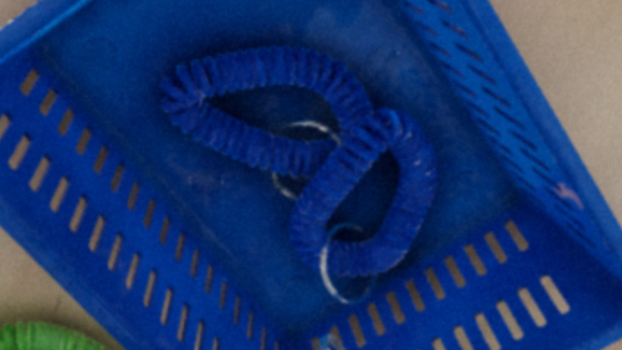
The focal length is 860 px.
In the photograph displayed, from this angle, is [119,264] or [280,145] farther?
[280,145]

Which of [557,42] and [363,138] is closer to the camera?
[363,138]

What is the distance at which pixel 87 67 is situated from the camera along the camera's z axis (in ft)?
0.759

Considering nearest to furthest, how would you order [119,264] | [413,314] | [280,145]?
[119,264] → [280,145] → [413,314]

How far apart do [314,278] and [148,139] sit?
7.1cm

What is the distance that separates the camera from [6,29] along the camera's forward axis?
16.9 centimetres

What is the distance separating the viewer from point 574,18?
249 millimetres

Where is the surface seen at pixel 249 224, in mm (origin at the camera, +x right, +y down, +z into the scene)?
(-19, 15, 262)

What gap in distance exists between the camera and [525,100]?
0.629 feet

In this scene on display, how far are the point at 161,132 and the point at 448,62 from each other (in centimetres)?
8.2

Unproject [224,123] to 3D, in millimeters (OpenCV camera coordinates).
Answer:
(-24, -14, 237)

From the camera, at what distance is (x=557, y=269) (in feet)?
0.807

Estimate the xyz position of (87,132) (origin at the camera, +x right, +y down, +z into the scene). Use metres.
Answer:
(-0.064, -0.012, 0.246)

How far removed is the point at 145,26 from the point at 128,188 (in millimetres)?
45

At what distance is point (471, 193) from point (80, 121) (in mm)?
119

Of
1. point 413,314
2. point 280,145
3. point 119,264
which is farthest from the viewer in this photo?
point 413,314

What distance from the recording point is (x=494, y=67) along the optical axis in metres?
0.193

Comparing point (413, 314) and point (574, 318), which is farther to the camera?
point (413, 314)

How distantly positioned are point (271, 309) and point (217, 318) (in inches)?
1.30

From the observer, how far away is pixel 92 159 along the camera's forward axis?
0.748 feet

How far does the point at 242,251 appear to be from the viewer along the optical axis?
266 millimetres

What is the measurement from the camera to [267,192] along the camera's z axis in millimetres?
258

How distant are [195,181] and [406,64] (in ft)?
0.229
